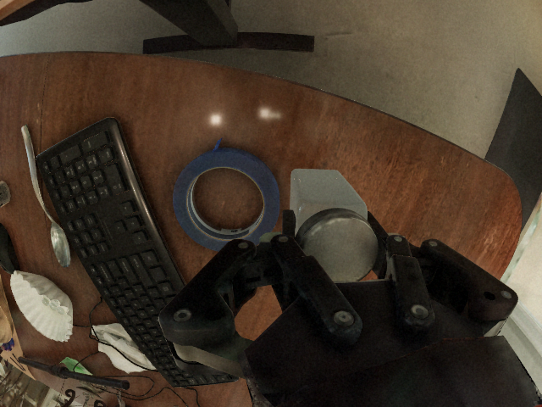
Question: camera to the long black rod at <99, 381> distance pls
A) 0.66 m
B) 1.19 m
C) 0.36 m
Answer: C

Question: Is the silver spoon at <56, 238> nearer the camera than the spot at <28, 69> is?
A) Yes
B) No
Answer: B

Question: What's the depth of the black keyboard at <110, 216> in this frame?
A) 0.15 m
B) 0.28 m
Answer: B

